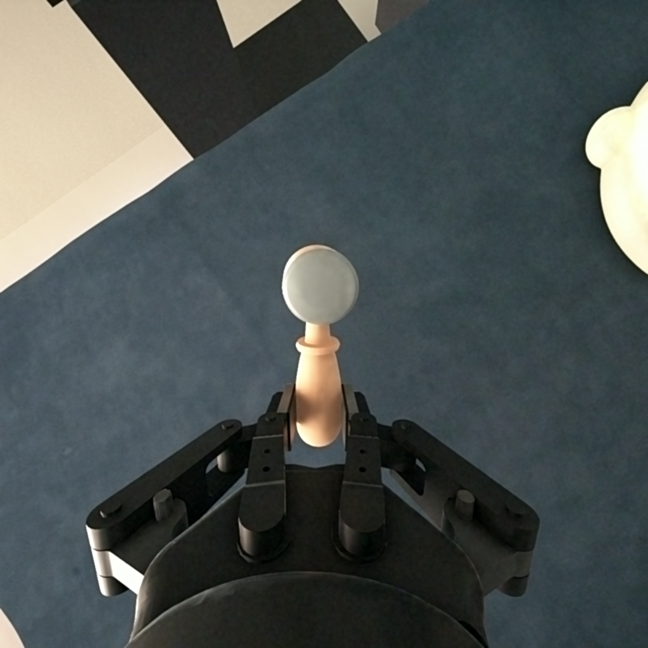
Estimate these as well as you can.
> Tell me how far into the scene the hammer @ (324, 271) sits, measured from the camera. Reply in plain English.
0.114 m.
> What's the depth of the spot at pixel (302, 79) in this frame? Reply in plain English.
I'd estimate 0.835 m.
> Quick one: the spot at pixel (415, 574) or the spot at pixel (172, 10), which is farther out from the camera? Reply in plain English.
The spot at pixel (172, 10) is further.
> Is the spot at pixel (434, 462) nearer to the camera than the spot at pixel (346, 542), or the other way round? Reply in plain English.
Looks like the spot at pixel (346, 542).
